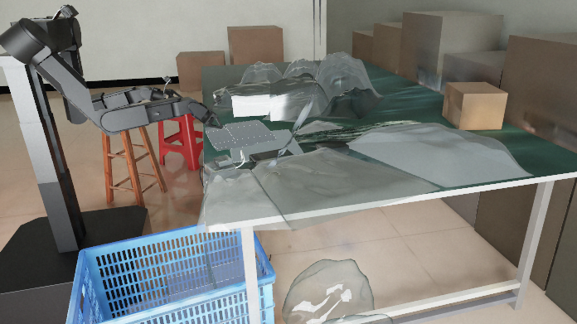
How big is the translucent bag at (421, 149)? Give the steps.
Actual size ≈ 58.8 cm
Edge pixels: (363, 134), (523, 177)
Apparent size = √((523 - 363)² + (177 - 134)²) = 166 px
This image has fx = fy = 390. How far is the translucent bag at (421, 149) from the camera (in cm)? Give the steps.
Depth = focal length · actual size / apparent size = 390 · 58.8 / 166 = 138.1 cm
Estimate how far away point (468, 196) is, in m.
2.408
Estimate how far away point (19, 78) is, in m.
1.498
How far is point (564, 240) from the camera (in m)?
1.731
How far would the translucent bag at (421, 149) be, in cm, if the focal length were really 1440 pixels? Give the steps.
Depth = focal length · actual size / apparent size = 1440 · 58.8 / 166 = 510.1 cm
